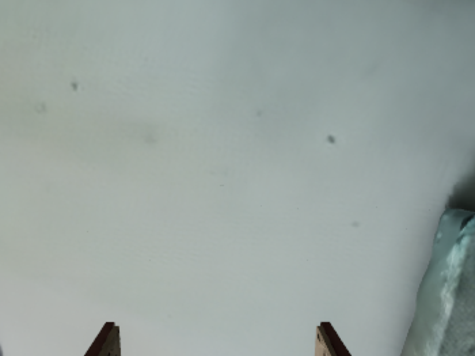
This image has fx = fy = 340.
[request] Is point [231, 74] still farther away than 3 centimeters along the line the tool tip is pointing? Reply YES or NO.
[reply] YES
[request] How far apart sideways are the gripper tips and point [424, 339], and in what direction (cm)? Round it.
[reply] 10 centimeters to the right
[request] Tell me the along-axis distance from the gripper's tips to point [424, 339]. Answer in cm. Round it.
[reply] around 3 centimeters
